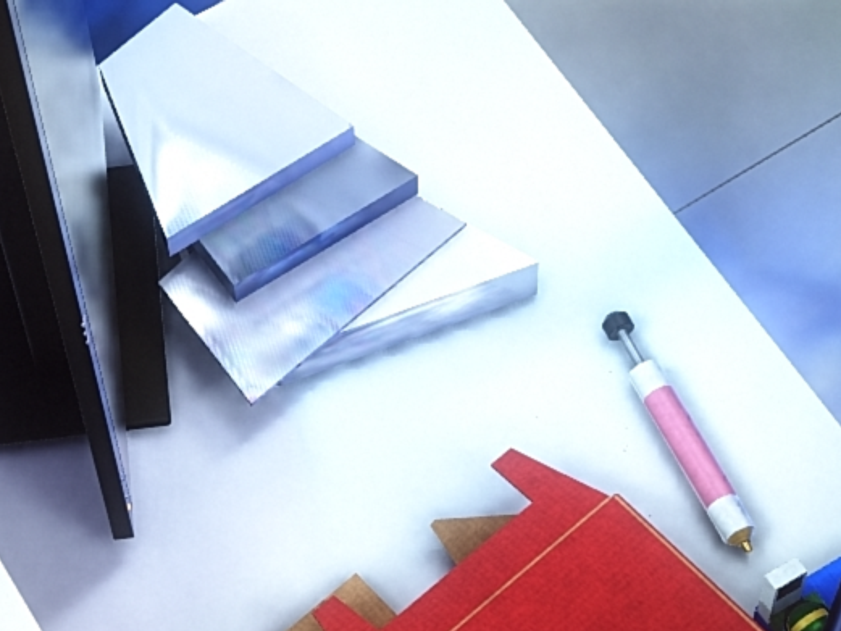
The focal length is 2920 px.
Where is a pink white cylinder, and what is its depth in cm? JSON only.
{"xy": [659, 394], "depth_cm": 194.8}
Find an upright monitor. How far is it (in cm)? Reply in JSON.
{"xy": [39, 108], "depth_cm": 151.0}
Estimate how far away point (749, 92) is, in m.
2.963
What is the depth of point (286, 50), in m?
2.132
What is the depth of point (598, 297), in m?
2.012
